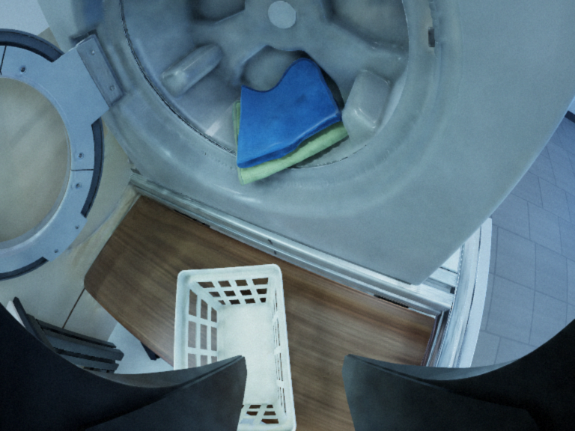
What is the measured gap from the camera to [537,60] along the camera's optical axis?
0.05 metres

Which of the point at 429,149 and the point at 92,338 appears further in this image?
the point at 92,338

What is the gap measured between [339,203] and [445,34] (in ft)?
0.45

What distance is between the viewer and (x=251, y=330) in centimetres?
26.3

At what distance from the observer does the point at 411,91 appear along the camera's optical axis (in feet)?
0.39

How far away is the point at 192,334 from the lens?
0.872ft

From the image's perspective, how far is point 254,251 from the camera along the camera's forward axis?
31.3 centimetres

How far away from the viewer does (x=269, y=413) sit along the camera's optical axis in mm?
216

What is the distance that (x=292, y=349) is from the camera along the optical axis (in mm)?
251

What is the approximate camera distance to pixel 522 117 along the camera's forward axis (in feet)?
0.24

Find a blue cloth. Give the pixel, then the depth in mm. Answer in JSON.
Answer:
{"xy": [313, 109], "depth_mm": 231}

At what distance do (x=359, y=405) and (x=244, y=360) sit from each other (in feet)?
0.15

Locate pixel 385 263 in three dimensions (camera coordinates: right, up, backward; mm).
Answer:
(87, -42, -223)

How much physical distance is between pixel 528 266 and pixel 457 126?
1.61 meters

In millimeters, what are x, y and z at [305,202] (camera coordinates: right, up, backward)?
(15, 11, -221)

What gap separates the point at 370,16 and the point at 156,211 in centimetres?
35.8

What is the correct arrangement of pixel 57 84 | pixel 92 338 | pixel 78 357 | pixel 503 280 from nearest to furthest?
1. pixel 57 84
2. pixel 78 357
3. pixel 92 338
4. pixel 503 280

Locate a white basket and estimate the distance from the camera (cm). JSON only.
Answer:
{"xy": [248, 320], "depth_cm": 26.9}
